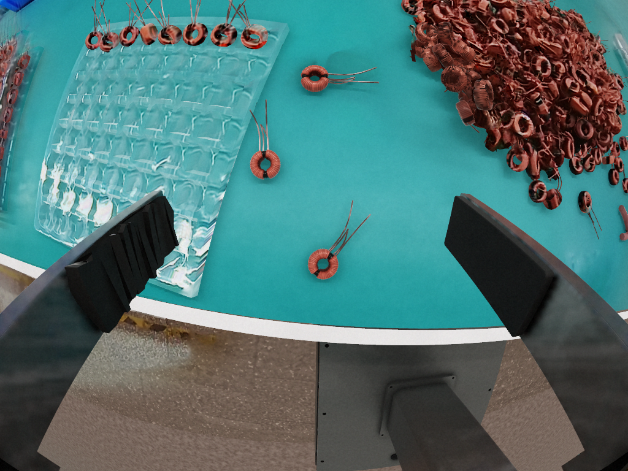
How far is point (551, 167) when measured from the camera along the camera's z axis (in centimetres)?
22.9

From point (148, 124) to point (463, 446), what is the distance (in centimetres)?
67.7

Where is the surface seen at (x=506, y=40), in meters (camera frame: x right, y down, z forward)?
(0.197, -0.199, 0.180)

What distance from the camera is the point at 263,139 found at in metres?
0.24

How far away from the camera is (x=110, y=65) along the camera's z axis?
8.65 inches

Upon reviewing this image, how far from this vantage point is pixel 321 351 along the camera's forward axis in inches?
22.24

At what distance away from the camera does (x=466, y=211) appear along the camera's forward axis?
76mm

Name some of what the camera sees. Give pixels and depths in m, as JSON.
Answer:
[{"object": "copper coil", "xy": [333, 268], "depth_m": 0.240}]

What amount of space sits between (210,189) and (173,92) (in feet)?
0.40

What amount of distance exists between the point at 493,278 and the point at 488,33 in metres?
0.31

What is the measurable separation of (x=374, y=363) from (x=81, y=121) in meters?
0.69

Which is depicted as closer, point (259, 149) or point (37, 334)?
point (37, 334)

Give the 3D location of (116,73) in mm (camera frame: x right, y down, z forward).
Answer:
(-228, -187, 218)

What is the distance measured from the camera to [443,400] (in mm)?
497

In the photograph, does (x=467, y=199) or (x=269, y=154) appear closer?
(x=467, y=199)

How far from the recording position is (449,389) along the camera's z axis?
1.749ft

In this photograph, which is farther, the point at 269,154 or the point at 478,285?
the point at 269,154

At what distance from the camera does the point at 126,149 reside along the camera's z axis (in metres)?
0.24
